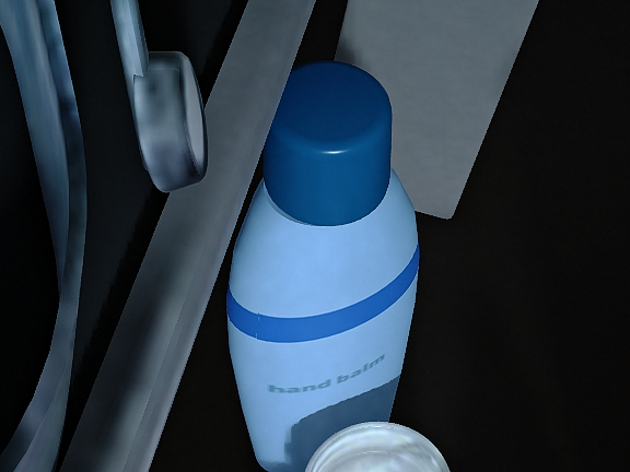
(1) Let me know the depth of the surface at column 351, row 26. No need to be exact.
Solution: About 40 cm.
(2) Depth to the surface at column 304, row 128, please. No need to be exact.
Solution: About 28 cm.
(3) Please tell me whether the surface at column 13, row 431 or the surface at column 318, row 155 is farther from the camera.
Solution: The surface at column 318, row 155.
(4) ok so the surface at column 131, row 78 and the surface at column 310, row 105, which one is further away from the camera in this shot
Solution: The surface at column 310, row 105.
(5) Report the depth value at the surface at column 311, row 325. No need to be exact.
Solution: About 32 cm.
